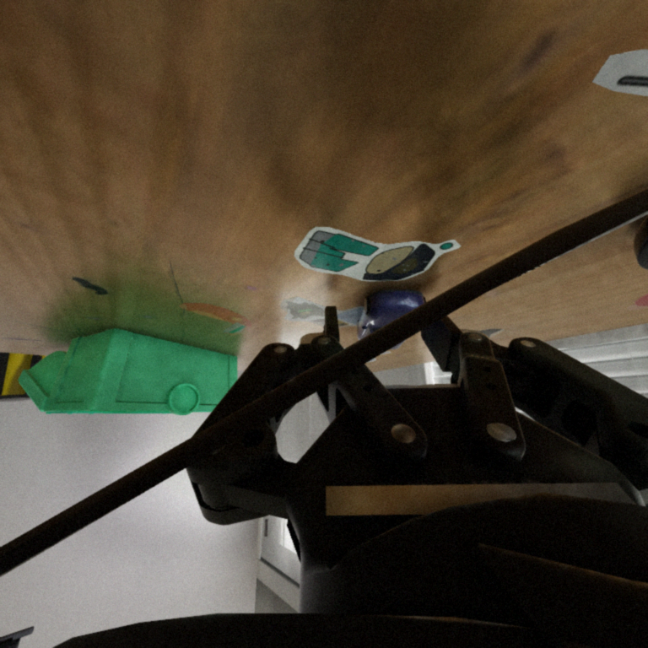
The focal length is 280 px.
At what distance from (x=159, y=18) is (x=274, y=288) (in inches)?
4.20

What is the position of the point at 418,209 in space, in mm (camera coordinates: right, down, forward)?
(31, -38, 92)

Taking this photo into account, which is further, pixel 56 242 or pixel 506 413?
pixel 56 242

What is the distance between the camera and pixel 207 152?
72mm

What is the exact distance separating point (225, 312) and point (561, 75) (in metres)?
0.175

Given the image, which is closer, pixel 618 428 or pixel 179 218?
pixel 618 428

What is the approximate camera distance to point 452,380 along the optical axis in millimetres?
129

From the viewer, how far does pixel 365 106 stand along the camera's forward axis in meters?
0.061

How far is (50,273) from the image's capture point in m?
0.133

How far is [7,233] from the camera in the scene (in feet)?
0.339

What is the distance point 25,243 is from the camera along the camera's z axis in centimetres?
10.9

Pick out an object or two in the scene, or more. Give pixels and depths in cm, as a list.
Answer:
- green box (80,372): 21.8 cm

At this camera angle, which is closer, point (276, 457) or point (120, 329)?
point (276, 457)

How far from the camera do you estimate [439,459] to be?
0.231ft

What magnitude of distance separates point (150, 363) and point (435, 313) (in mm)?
257

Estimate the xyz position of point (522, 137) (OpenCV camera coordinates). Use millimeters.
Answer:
(48, -45, 68)

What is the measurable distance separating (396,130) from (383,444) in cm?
7.5

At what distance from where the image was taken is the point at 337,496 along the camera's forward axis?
0.198 ft
